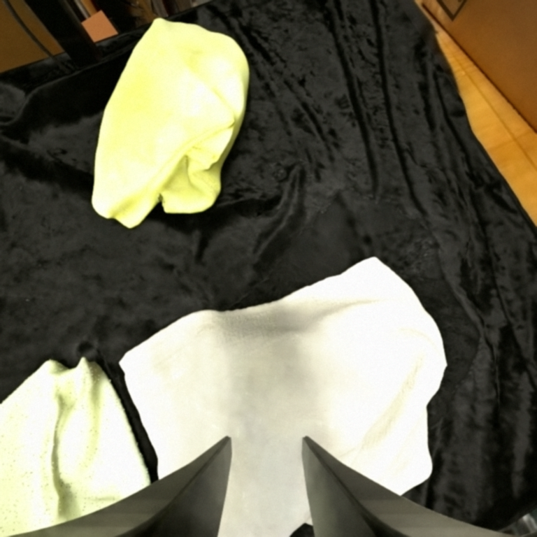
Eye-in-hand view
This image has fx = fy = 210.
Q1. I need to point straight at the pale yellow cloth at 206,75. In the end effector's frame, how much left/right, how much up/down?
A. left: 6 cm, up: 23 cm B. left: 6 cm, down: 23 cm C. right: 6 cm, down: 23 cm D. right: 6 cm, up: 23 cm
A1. A. left: 6 cm, up: 23 cm

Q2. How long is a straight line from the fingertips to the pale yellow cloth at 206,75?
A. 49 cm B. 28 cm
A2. B. 28 cm

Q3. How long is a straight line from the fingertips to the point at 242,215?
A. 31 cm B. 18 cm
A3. B. 18 cm

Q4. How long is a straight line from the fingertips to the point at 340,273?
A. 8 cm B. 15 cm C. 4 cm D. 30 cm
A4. B. 15 cm

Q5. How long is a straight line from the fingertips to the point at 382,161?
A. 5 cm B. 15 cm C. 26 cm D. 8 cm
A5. C. 26 cm

